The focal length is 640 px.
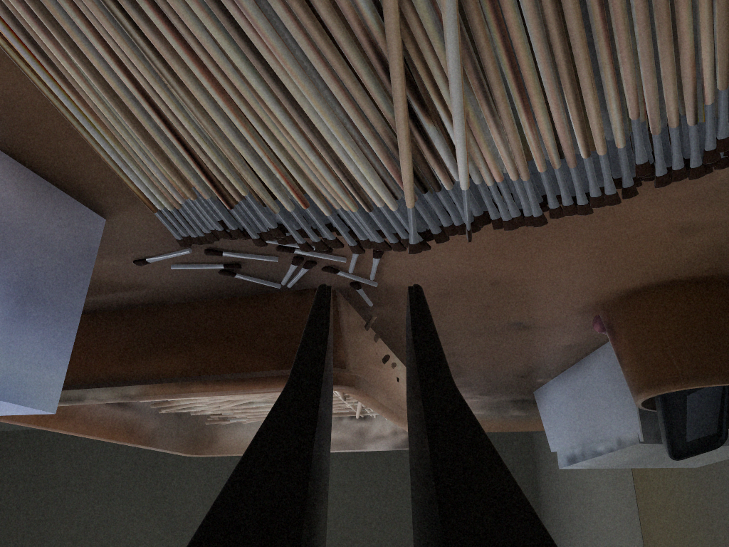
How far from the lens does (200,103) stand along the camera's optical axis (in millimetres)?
213

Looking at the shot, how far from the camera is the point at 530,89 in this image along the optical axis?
19.8 cm

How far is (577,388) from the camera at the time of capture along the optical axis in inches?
22.51

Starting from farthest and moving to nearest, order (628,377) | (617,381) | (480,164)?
(617,381) → (628,377) → (480,164)

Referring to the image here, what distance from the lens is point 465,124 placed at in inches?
8.12

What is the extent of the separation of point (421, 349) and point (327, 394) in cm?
2.3

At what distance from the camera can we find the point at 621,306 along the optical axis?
42.4 cm

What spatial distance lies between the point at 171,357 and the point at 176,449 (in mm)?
314

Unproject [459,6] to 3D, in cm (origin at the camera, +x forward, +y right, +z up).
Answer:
(17.5, 2.6, 7.3)

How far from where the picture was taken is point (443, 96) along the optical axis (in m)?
0.199

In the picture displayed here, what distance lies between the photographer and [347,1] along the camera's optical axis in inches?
6.48

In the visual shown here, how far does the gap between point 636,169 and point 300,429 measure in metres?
0.187

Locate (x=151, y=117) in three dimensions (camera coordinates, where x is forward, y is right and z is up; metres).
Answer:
(0.228, -0.076, 0.056)

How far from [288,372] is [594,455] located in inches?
12.35

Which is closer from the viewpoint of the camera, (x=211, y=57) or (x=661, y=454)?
(x=211, y=57)

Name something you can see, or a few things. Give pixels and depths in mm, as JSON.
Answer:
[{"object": "brown cylindrical holder", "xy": [665, 349], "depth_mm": 400}, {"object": "thin beige stick", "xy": [457, 108], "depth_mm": 197}]

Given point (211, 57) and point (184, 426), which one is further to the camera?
point (184, 426)

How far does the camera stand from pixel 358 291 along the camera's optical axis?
40.9cm
